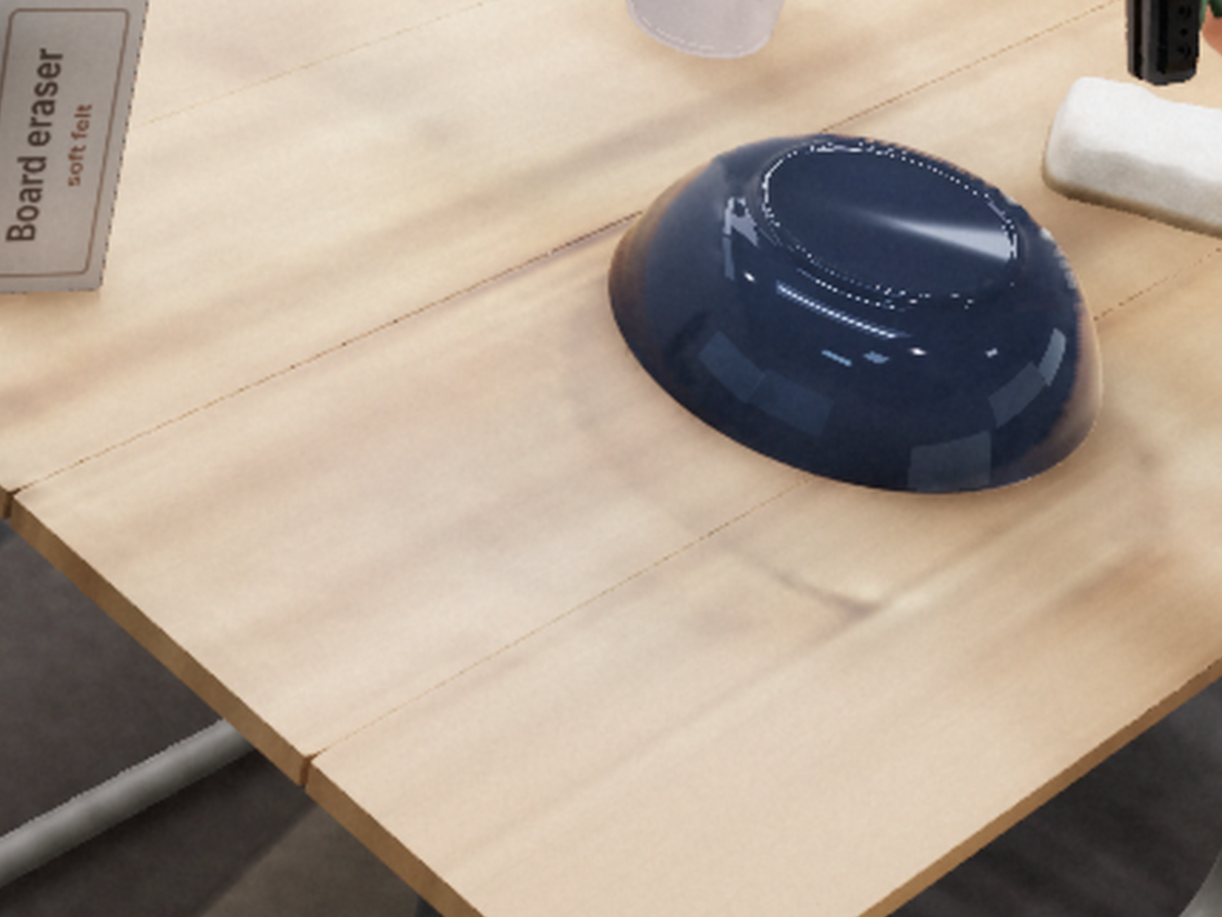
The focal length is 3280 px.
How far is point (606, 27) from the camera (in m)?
1.459
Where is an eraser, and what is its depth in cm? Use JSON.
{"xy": [38, 181], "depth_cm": 118.5}
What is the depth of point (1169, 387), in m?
1.312
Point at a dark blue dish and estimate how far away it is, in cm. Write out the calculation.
Position in the image: (946, 381)
Edge pixels: (625, 232), (1101, 390)
Size in pixels = sqrt((1101 - 625)^2 + (390 - 232)^2) = 502 px
True size ≈ 19.3 cm
Depth = focal length * true size / size in pixels = 3280 * 19.3 / 502 = 126.1 cm
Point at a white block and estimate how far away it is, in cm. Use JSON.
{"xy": [1174, 161], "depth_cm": 140.8}
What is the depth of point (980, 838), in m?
1.085
